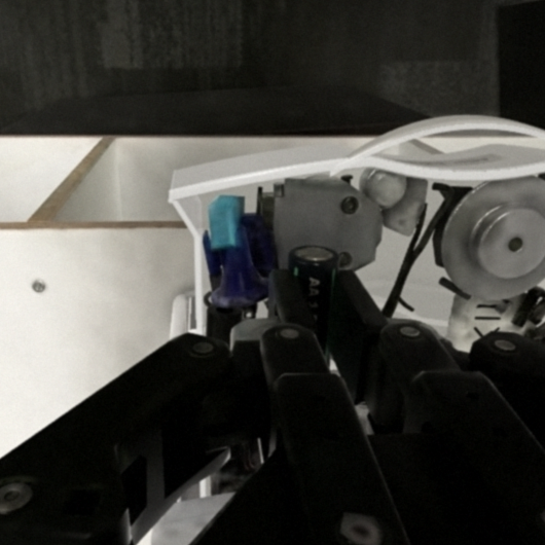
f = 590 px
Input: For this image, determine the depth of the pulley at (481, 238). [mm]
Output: 199
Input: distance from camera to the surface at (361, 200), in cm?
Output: 18.9
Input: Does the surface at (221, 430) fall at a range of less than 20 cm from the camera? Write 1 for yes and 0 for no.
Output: 1
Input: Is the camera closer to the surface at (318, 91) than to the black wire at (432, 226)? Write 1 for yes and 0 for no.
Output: 0
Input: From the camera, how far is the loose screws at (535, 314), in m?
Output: 0.221
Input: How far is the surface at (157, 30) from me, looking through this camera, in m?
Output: 1.053
